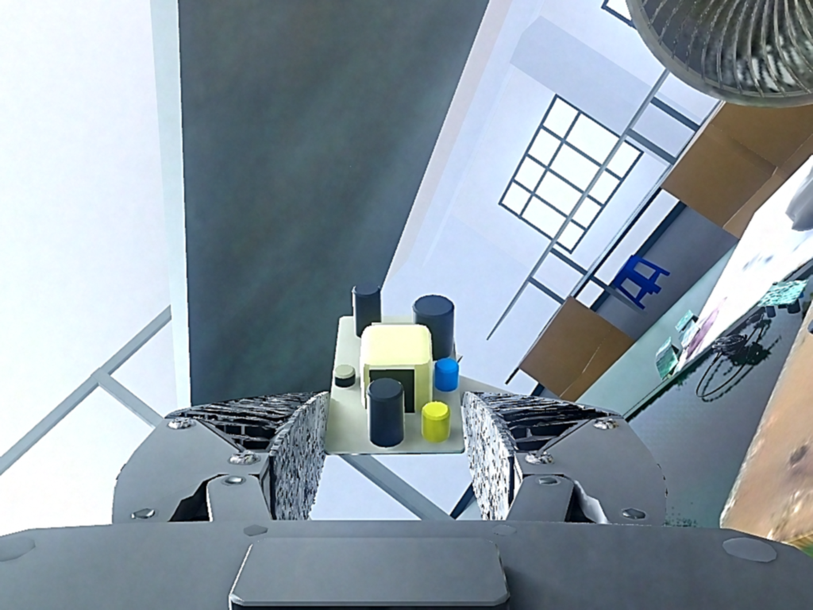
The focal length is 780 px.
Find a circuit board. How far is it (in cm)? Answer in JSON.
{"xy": [402, 364], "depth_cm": 19.1}
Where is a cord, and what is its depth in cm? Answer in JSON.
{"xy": [737, 341], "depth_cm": 85.0}
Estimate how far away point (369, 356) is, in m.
0.193
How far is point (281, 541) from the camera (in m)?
0.067
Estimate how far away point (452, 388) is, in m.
0.204
